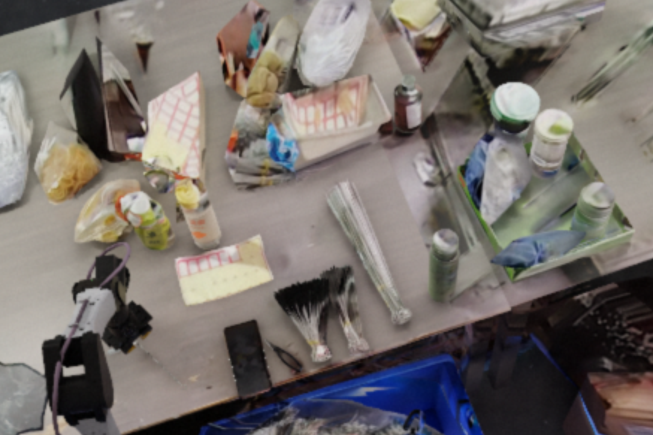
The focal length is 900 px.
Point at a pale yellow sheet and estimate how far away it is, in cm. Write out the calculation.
Location: (232, 260)
Edge pixels: (179, 284), (267, 258)
Apparent span = √((267 − 179)² + (284 − 258)²) = 92 px
Real span ≈ 20.1 cm
Depth = focal length × real span / apparent span = 900 × 20.1 / 92 = 196.6 cm
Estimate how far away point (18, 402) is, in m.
1.88
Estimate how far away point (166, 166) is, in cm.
203.9
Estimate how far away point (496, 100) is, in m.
1.98
